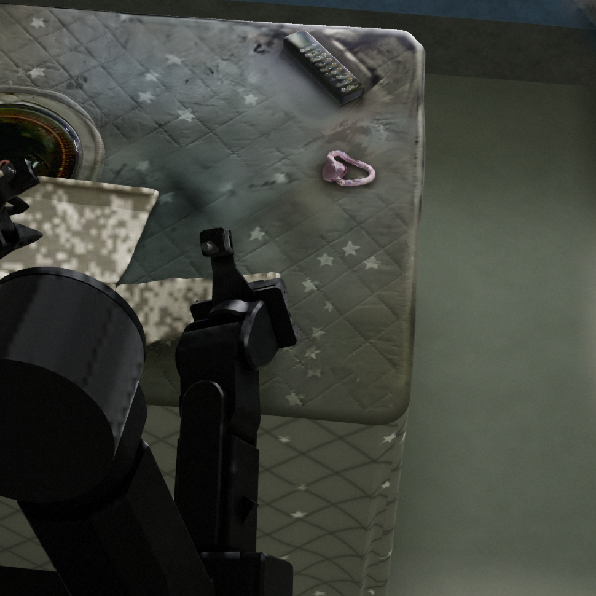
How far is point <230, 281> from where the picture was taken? 105.0 cm
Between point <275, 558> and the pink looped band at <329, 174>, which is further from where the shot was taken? The pink looped band at <329, 174>
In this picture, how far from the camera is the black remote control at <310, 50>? 151.4 cm
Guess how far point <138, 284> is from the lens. 125.1 cm
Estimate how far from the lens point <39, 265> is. 128.0 cm
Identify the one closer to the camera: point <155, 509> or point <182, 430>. Point <155, 509>
